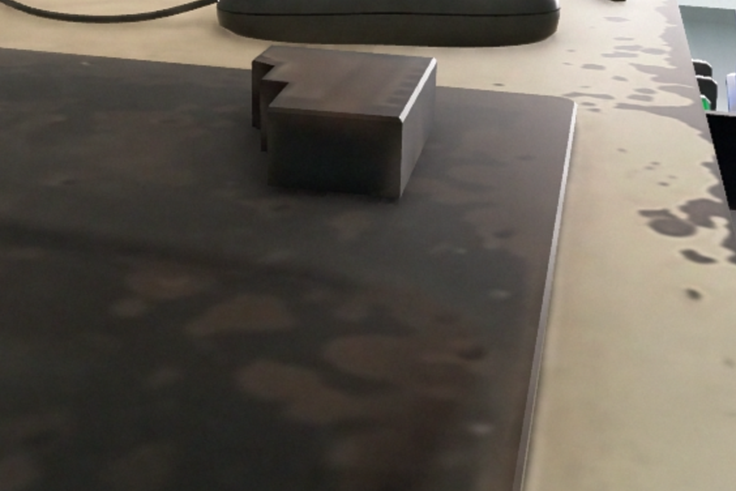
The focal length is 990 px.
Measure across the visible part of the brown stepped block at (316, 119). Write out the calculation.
Actual size ≈ 4.2 cm
Edge pixels: (251, 114), (431, 129)
Apparent size = √((431 - 251)² + (129 - 114)²) = 181 px
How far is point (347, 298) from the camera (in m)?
0.153
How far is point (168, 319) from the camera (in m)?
0.145
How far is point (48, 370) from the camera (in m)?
0.132
